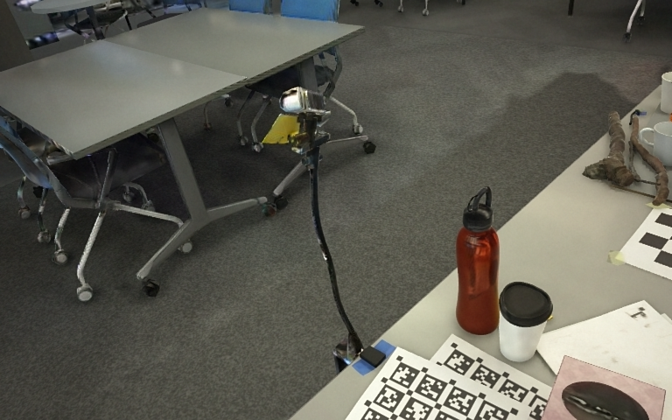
the red bottle at (x=486, y=312) distance to camera: 808 mm
depth difference (the thin curved brown stick at (x=661, y=192) farther than the spot at (x=500, y=408)): 326 mm
the thick brown wooden stick at (x=619, y=174) camera range: 1101 mm
the spot at (x=185, y=387) compared to the spot at (x=438, y=197), nearer: the spot at (x=185, y=387)
